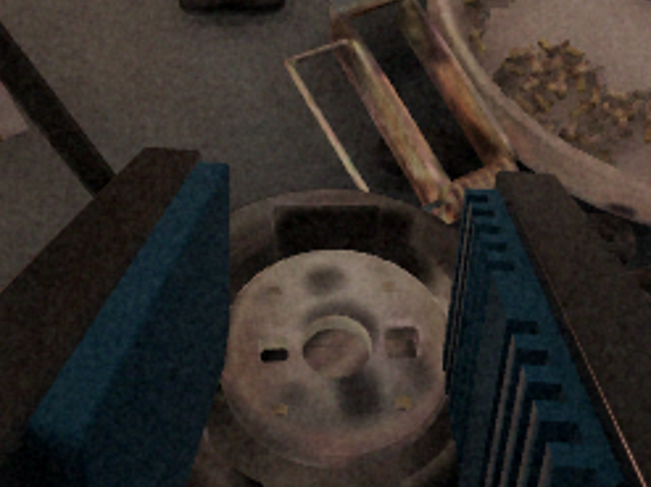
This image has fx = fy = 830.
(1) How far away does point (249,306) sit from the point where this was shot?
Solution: That's 91 mm.
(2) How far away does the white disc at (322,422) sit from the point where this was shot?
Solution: That's 83 mm.
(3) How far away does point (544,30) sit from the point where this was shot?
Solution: That's 183 mm.
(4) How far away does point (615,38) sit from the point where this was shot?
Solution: That's 181 mm.
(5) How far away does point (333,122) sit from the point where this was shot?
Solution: That's 172 mm.
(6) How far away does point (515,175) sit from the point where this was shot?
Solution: That's 81 mm.
